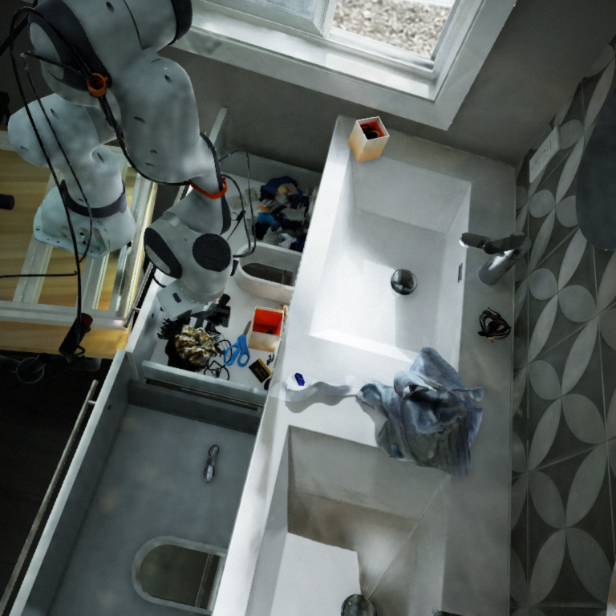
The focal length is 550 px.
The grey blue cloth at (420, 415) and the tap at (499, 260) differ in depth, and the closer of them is the grey blue cloth.
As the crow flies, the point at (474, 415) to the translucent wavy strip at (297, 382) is 35.0 cm.
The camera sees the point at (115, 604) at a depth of 109.2 cm.
